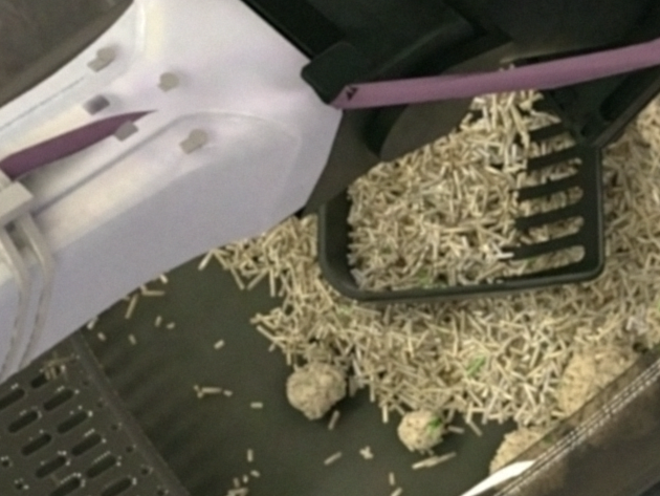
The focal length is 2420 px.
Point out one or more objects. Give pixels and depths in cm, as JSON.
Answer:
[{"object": "black litter scoop", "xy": [327, 245], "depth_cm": 94.6}]

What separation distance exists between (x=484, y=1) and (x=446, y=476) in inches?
11.63

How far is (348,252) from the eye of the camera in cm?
95.9

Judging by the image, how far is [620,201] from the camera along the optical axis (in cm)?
95.0

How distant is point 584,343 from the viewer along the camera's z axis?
3.100ft

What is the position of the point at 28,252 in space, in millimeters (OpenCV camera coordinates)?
(-72, 1, 580)

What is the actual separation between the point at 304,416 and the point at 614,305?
0.129 metres

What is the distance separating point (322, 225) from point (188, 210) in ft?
1.071

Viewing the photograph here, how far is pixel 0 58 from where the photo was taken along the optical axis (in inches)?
39.99

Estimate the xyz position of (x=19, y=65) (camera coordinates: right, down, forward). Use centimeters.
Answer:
(-13.1, -7.7, 101.4)

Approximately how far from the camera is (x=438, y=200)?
0.960 m

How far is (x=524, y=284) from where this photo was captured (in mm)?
921

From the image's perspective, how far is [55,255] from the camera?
1.915 feet

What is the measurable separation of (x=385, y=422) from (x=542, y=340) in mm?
69

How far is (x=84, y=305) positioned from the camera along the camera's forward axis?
614 millimetres
